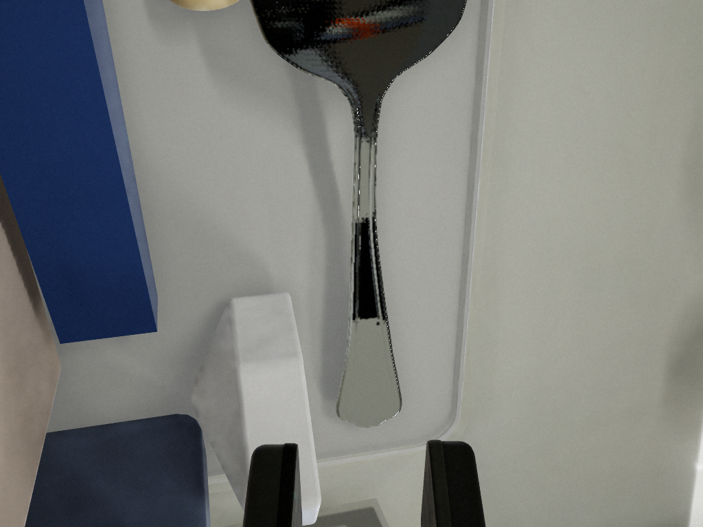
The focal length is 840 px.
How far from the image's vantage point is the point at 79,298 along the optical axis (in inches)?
7.62

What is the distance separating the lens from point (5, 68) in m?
0.151

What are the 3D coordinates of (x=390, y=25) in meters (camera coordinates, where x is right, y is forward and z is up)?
(0.008, 0.173, 0.049)

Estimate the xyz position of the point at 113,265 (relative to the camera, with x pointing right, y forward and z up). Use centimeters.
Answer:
(-5.3, 18.9, -0.1)

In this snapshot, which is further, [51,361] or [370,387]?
[370,387]

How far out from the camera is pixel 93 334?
0.203 meters

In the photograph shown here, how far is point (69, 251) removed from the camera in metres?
0.183

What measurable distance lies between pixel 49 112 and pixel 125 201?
2.5 centimetres

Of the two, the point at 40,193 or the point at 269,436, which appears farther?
the point at 269,436

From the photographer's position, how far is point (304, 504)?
19.2 centimetres

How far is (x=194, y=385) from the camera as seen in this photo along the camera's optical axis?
0.769ft

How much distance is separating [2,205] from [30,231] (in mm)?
13

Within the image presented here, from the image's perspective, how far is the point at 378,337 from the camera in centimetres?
23.0

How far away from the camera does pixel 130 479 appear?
22.2cm

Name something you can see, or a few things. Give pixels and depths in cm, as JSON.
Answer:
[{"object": "spatula", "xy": [370, 51], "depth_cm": 17.5}]

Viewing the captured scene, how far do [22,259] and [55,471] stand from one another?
63 mm

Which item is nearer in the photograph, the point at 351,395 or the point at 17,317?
the point at 17,317

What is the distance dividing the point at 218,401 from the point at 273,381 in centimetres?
2.1
